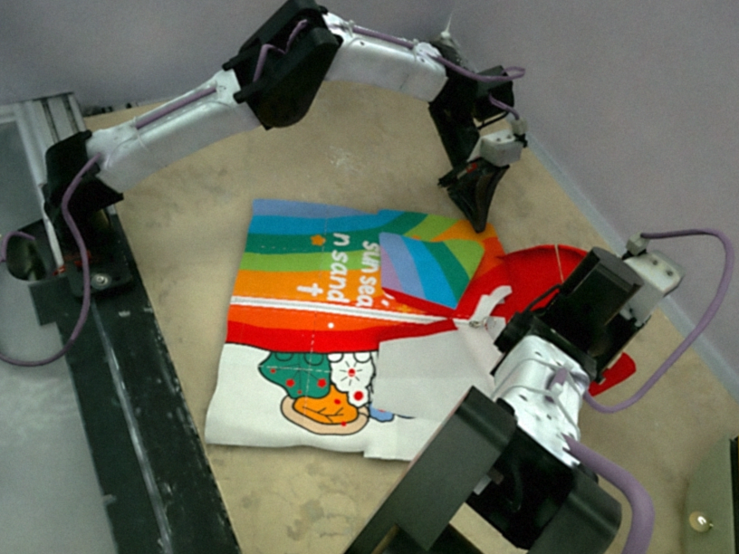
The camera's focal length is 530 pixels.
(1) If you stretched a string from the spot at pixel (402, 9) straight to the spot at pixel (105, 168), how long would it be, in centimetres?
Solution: 69.9
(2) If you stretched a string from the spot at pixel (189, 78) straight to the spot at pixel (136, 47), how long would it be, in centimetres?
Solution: 10.8
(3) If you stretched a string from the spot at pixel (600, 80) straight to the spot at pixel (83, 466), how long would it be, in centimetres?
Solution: 90.4
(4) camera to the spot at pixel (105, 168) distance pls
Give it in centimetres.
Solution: 61.4
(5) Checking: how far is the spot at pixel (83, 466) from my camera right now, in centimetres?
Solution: 59.9
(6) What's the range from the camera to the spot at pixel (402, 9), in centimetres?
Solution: 104.7
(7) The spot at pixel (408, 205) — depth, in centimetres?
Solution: 86.7
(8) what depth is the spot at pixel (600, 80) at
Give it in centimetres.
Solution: 84.3
